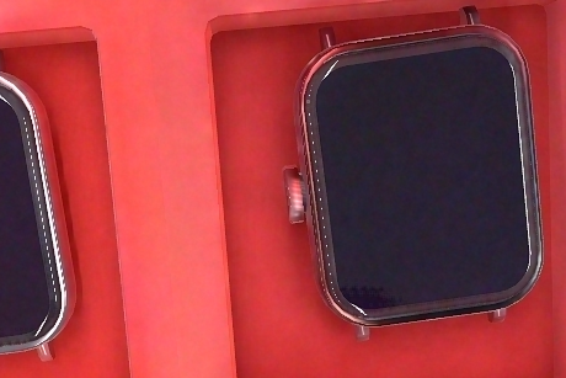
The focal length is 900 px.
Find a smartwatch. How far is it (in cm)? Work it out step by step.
Location: (433, 145)
Opposite edges: (393, 35), (432, 320)
Apparent span = √((432 − 393)² + (320 − 35)²) = 288 px
Real span ≈ 4.4 cm
Depth = focal length × real span ÷ apparent span = 900 × 4.4 ÷ 288 = 13.8 cm
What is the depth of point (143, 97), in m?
0.134
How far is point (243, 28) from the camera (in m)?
0.146
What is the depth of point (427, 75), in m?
0.135
